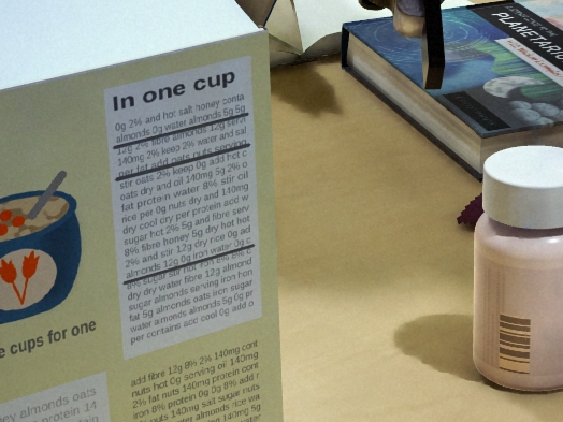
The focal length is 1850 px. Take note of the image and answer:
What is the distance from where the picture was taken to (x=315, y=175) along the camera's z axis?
97.6 cm

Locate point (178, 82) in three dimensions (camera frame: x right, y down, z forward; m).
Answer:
(-0.033, -0.041, 0.592)

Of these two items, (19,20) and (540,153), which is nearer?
(19,20)

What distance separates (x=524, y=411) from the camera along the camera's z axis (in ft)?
2.438

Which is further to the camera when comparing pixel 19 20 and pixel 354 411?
pixel 354 411

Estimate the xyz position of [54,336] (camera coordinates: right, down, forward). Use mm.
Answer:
(-73, 40, 599)

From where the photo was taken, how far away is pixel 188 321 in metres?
0.626

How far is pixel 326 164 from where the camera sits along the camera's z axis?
3.245ft

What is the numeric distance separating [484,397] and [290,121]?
1.082 ft

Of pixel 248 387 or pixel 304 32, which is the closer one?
pixel 248 387

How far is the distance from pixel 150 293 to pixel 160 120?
6.0 cm

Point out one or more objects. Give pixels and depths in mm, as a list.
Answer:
- pill bottle [527, 288]: 736 mm

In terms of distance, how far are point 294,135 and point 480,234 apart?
0.297 meters

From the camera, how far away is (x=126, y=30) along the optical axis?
591 millimetres

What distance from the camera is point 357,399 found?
75.7 centimetres

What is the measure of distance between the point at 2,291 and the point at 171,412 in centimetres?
8.4

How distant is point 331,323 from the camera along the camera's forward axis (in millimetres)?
820

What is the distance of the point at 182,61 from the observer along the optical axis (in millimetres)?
590
